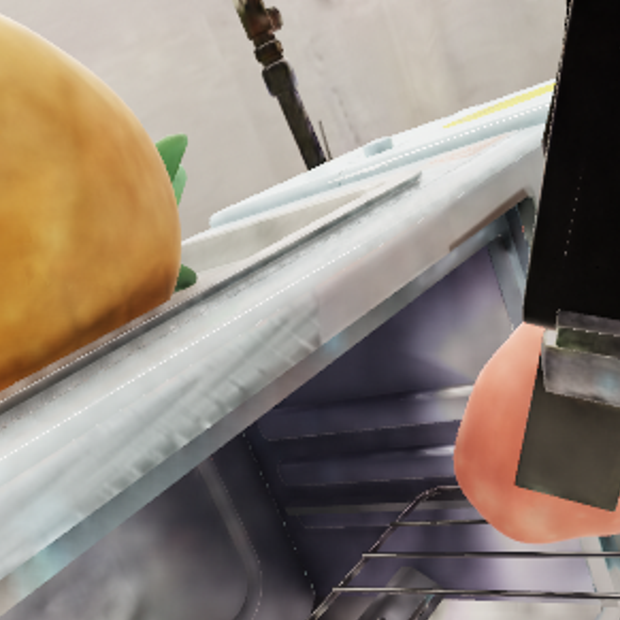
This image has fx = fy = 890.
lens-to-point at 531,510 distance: 0.2 meters
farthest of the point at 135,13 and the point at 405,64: The point at 405,64
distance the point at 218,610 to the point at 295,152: 1.0 meters
